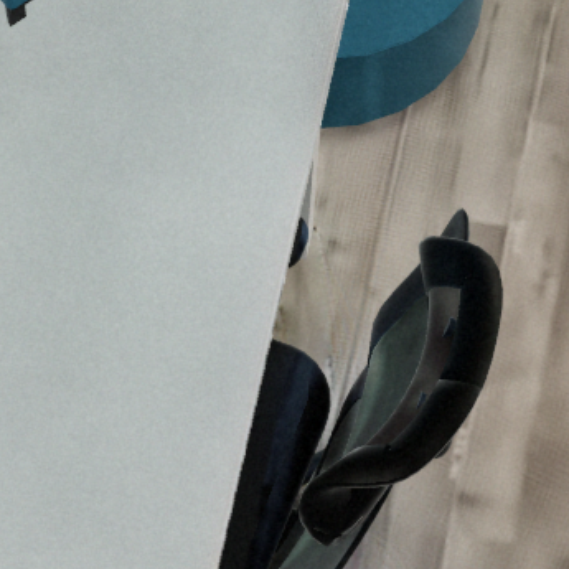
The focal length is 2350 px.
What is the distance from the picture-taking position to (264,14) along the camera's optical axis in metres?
3.07

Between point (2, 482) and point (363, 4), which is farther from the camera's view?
point (363, 4)

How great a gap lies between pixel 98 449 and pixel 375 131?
119.0 cm

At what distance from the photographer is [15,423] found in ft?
9.28

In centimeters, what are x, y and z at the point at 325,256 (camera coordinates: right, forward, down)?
(6.6, 375.6, -4.5)

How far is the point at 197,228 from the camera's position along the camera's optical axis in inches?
115.74

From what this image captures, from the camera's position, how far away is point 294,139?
299.5 cm

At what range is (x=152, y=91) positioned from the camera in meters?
3.02

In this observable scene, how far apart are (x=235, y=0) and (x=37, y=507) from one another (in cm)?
73.7

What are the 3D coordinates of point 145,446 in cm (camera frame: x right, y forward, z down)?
(-16.6, 281.9, 19.3)

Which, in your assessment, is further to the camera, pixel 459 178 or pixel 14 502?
pixel 459 178

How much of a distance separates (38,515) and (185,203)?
0.44m

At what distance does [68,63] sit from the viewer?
3.03m

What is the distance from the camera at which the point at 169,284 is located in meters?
2.91

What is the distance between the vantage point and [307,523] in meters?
2.47

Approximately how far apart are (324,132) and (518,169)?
1.053 ft
